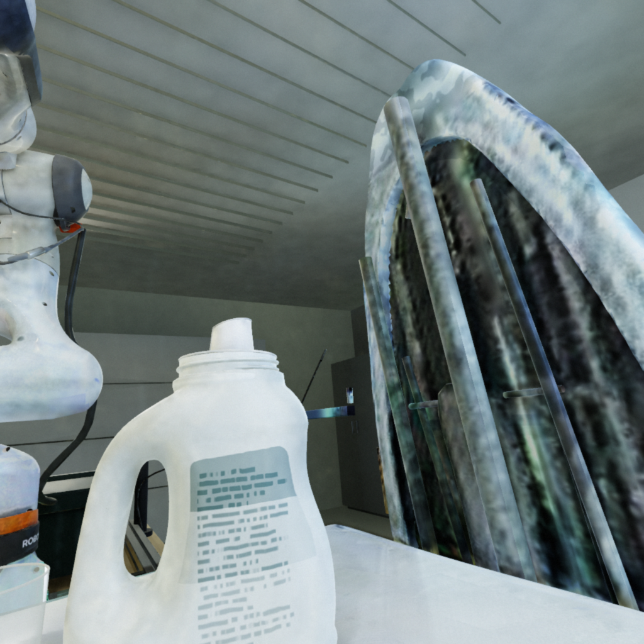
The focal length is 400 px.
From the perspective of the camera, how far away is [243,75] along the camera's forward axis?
5.945ft

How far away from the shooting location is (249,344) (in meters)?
0.28

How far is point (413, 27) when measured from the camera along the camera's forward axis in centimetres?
165.1

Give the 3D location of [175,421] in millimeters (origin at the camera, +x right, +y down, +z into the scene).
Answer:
(-86, 58, 234)

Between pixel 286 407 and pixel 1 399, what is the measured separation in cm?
49.4

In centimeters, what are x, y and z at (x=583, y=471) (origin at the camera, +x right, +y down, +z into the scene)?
(19.9, 11.4, 30.3)

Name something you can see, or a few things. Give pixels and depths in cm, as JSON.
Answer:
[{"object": "detergent bottle", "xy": [224, 490], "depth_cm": 22.5}]

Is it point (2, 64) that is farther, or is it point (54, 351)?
point (54, 351)

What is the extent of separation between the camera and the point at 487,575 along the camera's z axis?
32.9cm

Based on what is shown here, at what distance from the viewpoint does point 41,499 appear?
61.9 cm

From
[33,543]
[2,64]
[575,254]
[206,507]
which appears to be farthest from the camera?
[33,543]

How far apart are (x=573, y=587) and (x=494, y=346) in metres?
0.22

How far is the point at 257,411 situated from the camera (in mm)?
243

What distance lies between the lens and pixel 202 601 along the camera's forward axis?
0.690 ft

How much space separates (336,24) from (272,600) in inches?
76.48

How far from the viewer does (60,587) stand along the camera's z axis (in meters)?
0.79

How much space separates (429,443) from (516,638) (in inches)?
8.92
